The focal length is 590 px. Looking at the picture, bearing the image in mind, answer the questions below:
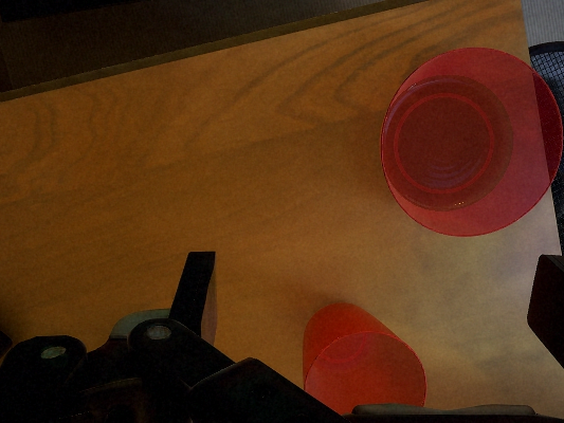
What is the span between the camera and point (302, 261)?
1.401 feet

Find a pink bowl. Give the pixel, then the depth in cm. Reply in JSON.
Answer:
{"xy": [498, 151], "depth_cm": 42.6}

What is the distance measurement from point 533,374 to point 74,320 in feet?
1.141

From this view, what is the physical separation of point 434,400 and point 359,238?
14.1cm

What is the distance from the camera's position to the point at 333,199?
0.422 meters

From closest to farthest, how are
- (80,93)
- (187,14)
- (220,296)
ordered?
1. (80,93)
2. (220,296)
3. (187,14)

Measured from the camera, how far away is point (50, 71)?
1.109 m

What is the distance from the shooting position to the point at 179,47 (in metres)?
1.124

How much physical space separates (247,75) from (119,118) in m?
0.092

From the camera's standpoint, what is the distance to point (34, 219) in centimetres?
40.5

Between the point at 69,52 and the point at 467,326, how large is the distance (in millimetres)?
939

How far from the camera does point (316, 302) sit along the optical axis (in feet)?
1.420

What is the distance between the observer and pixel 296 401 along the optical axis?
0.284ft

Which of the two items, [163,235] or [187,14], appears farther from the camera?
[187,14]

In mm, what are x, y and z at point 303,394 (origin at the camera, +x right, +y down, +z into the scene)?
(3, 27, 88)

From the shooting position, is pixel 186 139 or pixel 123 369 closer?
pixel 123 369

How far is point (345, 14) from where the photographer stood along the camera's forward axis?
1.463 ft

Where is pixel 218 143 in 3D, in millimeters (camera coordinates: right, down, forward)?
(-44, -47, 408)
